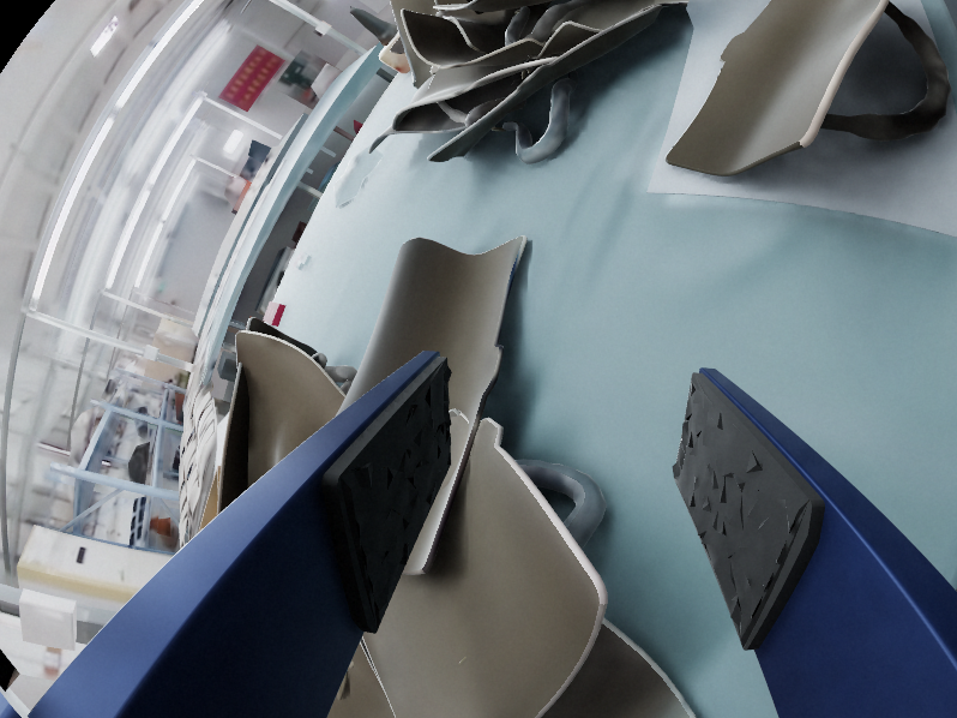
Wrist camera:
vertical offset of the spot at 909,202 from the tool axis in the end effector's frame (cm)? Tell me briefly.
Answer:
Target offset 9 cm up.
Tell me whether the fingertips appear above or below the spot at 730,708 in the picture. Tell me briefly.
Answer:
The fingertips appear above the spot at 730,708 in the picture.
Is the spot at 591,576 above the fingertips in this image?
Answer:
No.
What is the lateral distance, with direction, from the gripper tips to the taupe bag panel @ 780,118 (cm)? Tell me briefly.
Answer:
For the taupe bag panel @ 780,118: 12 cm to the right.
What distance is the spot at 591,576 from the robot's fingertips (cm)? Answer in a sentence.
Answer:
The spot at 591,576 is 9 cm away.
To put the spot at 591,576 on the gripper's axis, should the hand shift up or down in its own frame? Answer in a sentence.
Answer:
To aim directly at the spot at 591,576, the end effector must shift, in its own frame, down.
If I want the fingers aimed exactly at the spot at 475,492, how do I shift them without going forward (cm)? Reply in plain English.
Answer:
5 cm to the left and 10 cm down in the tool frame.
